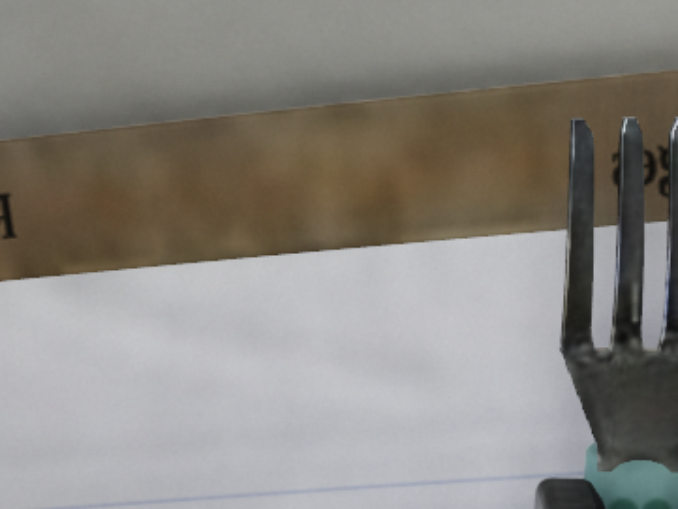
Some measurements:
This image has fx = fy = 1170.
The surface at (474, 359) is further than the fork located at (645, 444) by how much in mm?
33
The surface at (29, 10) — depth in mm?
218
Compute the depth of the surface at (534, 327) in camera coordinates. (Unit: mm)
185
How far is the surface at (2, 203) from where the picture was taken in mm?
189
Is distance camera to the surface at (564, 432) smaller than 130 millimetres? True or false?
False.
Can you tell how far the surface at (412, 198) is from the camera in mm?
183
Tell me if the surface at (387, 350) is nearer to the camera than 110 millimetres. True or false?
False.
Judging from the image, how far is the surface at (564, 432) from the surface at (474, 359) in mm?
19
